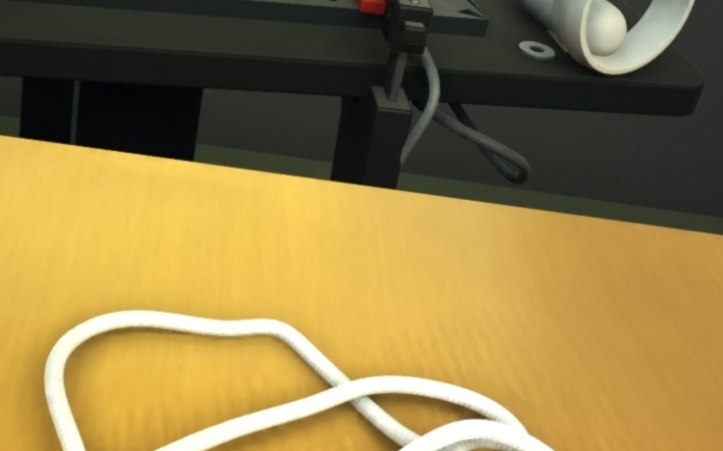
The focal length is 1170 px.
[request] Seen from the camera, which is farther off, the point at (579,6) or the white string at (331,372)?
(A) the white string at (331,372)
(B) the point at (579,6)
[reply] (B)
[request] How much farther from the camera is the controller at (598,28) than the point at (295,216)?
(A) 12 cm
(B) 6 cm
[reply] (A)
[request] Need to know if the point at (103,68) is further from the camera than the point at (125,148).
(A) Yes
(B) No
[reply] (B)
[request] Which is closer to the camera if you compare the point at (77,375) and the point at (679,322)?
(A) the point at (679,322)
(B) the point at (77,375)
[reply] (B)
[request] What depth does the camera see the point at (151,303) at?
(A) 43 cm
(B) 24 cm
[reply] (A)
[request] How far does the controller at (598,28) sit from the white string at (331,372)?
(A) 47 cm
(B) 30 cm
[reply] (B)
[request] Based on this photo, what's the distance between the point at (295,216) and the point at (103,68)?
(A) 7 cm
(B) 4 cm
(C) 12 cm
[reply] (C)
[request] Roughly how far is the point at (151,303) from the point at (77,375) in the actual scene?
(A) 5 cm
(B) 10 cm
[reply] (A)
